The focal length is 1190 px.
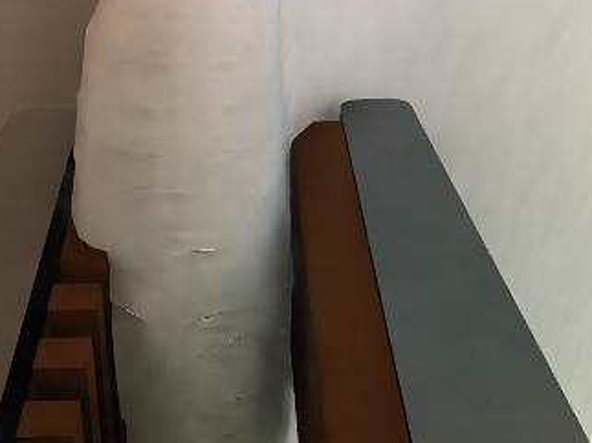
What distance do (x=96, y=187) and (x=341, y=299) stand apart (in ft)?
0.038

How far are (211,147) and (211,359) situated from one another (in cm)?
1.0

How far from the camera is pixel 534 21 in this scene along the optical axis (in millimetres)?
89

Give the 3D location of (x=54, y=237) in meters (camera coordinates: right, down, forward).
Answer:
(-0.012, 0.001, 0.056)

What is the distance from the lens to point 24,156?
0.202 feet

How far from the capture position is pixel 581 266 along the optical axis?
0.116 metres

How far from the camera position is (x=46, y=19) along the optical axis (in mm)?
128

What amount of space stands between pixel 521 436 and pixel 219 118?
0.019 m

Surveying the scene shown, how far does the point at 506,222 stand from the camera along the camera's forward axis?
0.324ft

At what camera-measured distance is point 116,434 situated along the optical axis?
56 millimetres

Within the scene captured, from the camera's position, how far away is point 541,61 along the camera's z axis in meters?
0.093

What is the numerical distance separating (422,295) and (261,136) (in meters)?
0.010

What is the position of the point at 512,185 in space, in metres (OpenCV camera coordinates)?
(0.017, -0.003, 0.097)

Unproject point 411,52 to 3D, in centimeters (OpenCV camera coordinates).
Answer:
(0.7, -1.1, 7.6)

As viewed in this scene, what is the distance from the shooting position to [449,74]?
0.082 m

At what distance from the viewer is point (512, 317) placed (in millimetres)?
48
